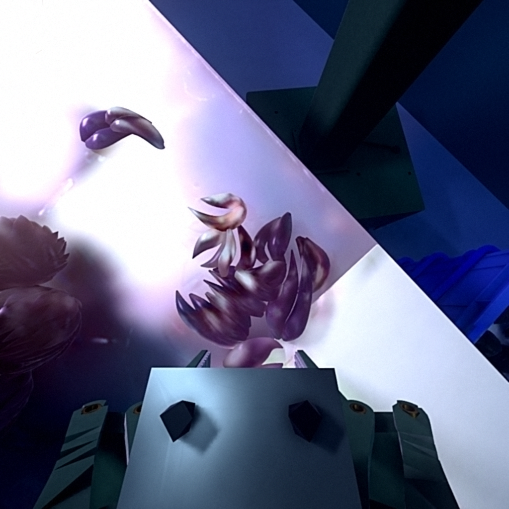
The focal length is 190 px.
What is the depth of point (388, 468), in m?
0.066
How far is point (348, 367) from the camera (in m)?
0.162
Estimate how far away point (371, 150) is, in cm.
69.0
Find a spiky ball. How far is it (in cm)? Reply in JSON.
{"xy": [23, 328], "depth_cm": 10.9}
